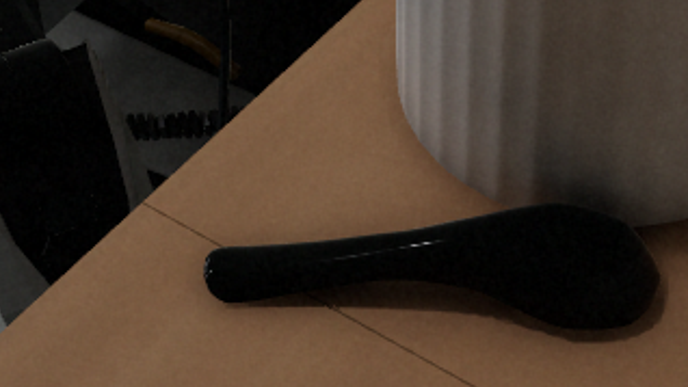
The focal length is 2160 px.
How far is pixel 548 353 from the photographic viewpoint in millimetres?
698

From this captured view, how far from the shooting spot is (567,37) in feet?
2.221

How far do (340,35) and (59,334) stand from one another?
16.7 cm

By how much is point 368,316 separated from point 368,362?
19 millimetres

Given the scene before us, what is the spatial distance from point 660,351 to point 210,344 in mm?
146

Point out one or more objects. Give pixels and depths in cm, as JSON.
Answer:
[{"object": "black utensil", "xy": [531, 243], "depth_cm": 69.8}]

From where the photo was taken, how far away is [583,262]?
696 millimetres

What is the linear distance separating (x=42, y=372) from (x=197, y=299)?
0.057 m

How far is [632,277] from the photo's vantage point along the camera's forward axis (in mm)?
701

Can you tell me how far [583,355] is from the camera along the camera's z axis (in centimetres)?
69.7

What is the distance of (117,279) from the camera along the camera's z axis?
2.387ft

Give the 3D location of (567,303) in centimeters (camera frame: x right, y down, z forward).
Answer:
(7.2, 3.5, 69.4)

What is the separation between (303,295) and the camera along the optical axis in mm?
720

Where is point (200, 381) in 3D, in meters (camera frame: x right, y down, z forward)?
(-0.046, 0.061, 0.697)

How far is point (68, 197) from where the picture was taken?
100.1 centimetres
